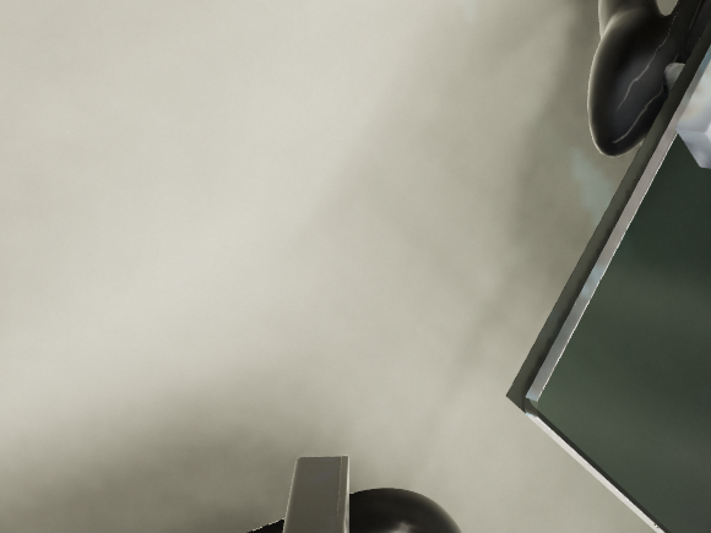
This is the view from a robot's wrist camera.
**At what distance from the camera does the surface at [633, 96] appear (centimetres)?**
21 cm

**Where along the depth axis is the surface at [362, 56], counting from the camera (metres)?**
0.21 m

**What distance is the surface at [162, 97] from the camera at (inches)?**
7 in

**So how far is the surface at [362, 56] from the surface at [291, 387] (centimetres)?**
6 cm

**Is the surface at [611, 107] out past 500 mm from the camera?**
no

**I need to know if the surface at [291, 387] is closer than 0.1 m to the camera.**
no

